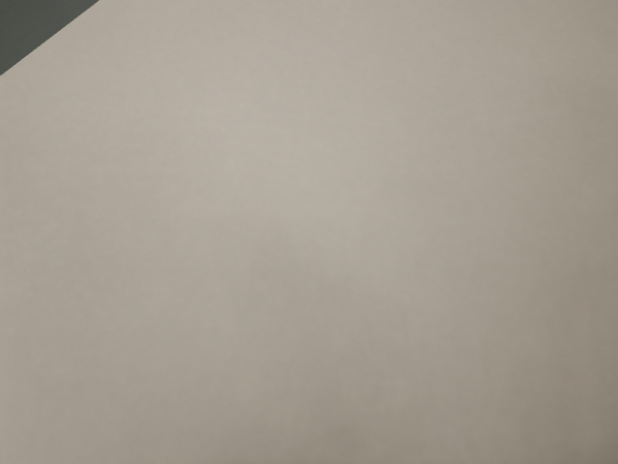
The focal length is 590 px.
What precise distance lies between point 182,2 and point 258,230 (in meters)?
0.109

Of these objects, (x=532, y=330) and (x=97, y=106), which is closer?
(x=532, y=330)

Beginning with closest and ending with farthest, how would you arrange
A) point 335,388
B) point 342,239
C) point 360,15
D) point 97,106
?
point 335,388, point 342,239, point 97,106, point 360,15

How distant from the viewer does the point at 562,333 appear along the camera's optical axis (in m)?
0.182

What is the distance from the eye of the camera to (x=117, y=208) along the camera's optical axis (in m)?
0.198

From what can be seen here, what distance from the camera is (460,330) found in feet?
0.596

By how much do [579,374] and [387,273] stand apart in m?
0.064

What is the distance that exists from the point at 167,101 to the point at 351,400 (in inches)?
4.94

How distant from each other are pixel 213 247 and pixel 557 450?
11.8 centimetres

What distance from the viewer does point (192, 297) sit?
7.27 inches

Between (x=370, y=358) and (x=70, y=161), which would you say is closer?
(x=370, y=358)

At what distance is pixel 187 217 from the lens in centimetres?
19.7

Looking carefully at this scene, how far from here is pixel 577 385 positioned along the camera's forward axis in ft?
0.574

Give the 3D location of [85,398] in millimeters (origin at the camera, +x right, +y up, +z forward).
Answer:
(-64, -48, 170)

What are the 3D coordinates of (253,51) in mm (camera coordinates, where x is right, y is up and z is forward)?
(-22, 70, 229)

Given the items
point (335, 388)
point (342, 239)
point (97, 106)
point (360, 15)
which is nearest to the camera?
point (335, 388)

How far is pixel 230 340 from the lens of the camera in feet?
0.586

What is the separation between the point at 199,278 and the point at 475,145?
0.108 m

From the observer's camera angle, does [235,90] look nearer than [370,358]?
No

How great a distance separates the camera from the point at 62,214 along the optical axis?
19.6 centimetres

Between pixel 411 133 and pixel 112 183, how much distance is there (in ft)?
0.350

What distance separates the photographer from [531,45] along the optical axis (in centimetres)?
23.4

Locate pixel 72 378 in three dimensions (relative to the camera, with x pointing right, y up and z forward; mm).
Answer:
(-69, -43, 173)
